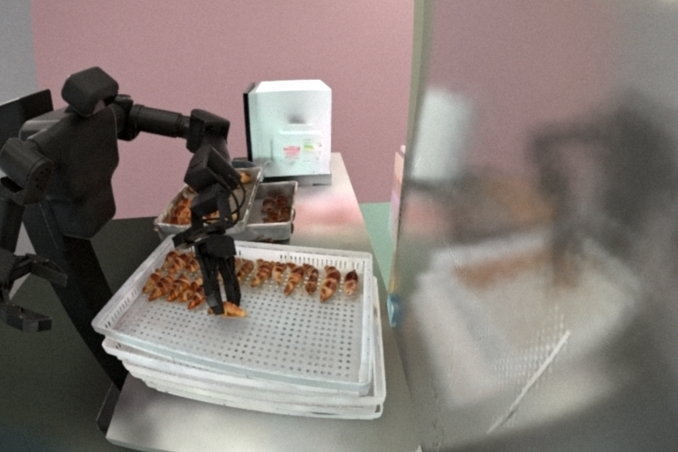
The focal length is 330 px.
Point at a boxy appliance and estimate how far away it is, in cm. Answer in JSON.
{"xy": [283, 151], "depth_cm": 168.8}
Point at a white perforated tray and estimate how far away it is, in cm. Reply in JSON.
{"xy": [286, 375], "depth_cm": 51.6}
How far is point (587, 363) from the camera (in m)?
0.206
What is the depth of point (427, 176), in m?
0.656
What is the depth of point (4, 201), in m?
0.468
